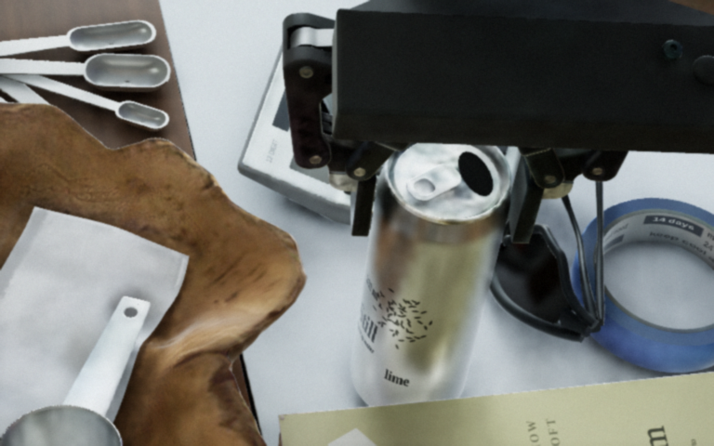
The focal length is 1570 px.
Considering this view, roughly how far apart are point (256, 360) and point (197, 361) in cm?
6.5

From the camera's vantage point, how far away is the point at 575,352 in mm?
784

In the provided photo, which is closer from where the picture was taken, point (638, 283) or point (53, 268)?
point (53, 268)

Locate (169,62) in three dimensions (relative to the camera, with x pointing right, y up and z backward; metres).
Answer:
(-0.105, 0.090, -0.886)

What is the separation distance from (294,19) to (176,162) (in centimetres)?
20.2

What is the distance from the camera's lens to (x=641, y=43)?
0.477m

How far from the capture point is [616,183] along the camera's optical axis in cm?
85.8

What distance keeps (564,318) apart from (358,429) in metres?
0.120

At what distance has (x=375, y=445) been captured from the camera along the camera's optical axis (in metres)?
0.698

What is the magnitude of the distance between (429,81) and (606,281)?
370 mm

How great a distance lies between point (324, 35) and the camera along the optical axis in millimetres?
578

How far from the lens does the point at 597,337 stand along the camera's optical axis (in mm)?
785

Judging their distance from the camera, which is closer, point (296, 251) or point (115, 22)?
point (296, 251)

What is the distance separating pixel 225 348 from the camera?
70.3 cm

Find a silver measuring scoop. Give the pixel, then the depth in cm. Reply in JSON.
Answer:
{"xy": [85, 402], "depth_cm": 68.7}

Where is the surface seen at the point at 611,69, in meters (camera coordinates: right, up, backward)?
(0.077, 0.046, -0.474)

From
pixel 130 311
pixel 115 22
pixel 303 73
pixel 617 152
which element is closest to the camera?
pixel 303 73

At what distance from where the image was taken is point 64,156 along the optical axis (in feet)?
2.548
